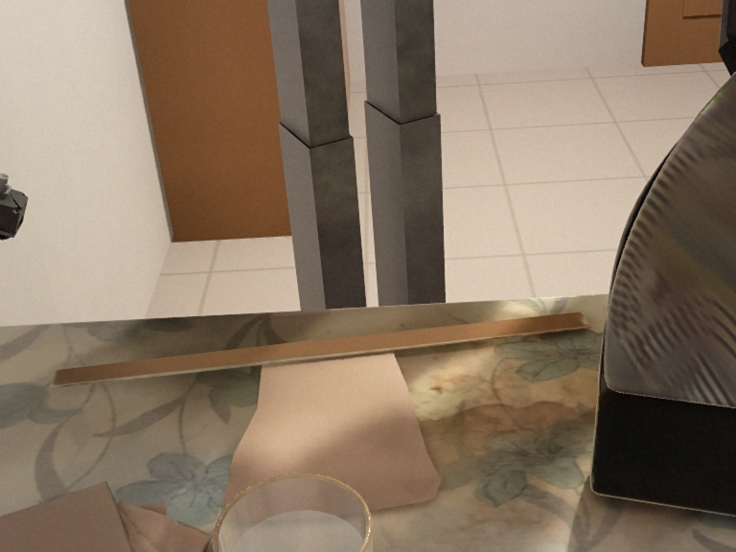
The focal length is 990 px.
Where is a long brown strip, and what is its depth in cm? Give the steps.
Position in the image: (307, 354)
Opposite edges: (51, 378), (586, 319)
Size in the image = √((586 − 51)² + (378 − 319)²) = 538 px
True size ≈ 45.3 cm
Distance = focal length × true size / size in the image = 990 × 45.3 / 538 = 83.4 cm
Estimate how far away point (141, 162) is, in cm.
242.9
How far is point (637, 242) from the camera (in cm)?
57.6
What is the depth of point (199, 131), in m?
2.519
